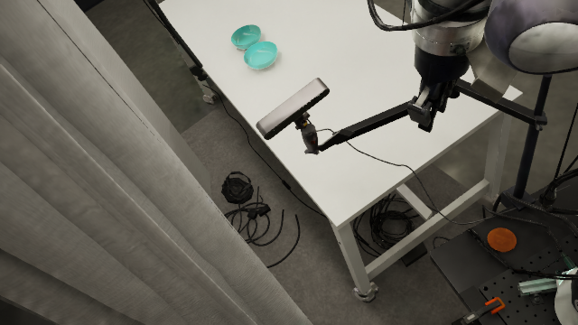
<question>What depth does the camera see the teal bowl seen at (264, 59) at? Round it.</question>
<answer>1.9 m</answer>
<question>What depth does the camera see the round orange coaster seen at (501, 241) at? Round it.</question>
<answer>1.1 m</answer>
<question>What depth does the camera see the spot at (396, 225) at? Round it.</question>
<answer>2.1 m</answer>
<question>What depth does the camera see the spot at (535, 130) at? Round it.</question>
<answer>1.0 m</answer>
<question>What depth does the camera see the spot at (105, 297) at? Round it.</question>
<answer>0.4 m</answer>
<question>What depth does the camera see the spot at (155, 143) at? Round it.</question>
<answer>0.4 m</answer>
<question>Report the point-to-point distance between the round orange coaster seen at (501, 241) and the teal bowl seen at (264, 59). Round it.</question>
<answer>1.2 m</answer>
